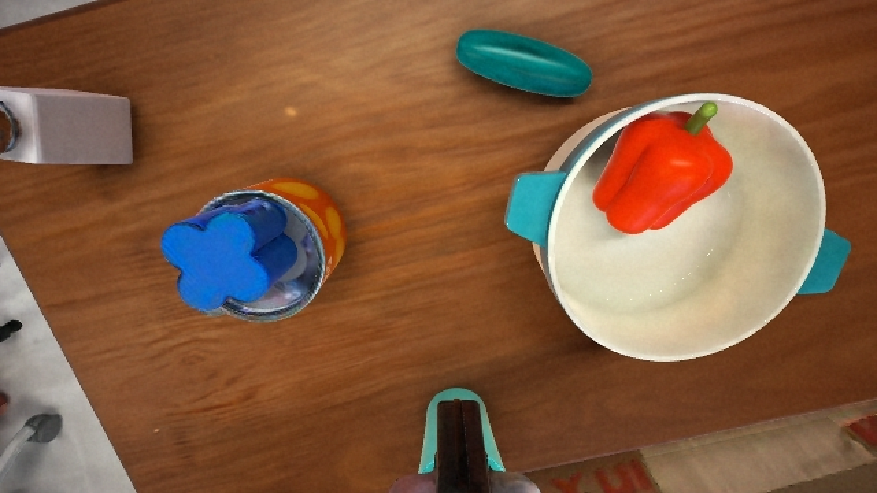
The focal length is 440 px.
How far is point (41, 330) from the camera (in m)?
1.08
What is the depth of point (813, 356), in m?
0.28
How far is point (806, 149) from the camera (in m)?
0.19
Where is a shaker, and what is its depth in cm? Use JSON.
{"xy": [52, 114], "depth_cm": 19.1}
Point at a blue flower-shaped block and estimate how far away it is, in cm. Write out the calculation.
Location: (229, 254)
Edge pixels: (181, 272), (288, 236)
Span in the image = √((288 - 181)² + (272 - 236)²) = 113 px
True span ≈ 4.7 cm
Distance from the camera = focal length × true span / span in the image = 440 × 4.7 / 113 = 18.3 cm
